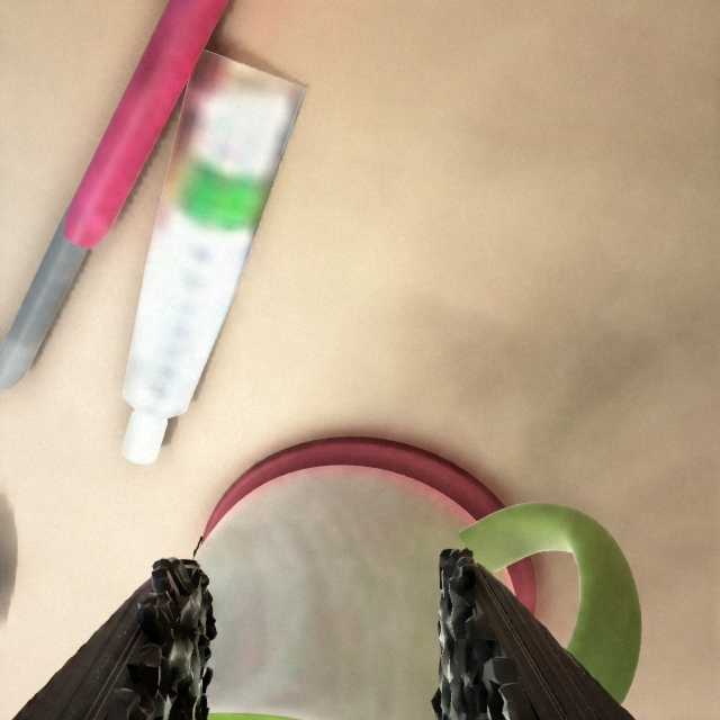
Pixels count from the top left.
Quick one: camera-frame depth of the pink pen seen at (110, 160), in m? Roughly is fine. about 0.18 metres
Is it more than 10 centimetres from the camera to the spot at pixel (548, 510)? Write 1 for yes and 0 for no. 1
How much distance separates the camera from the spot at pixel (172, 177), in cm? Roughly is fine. about 18 centimetres
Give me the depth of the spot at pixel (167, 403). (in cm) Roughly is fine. about 20 centimetres
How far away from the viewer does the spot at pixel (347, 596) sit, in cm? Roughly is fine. about 16 centimetres
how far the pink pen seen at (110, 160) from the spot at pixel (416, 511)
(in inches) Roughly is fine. about 4 inches
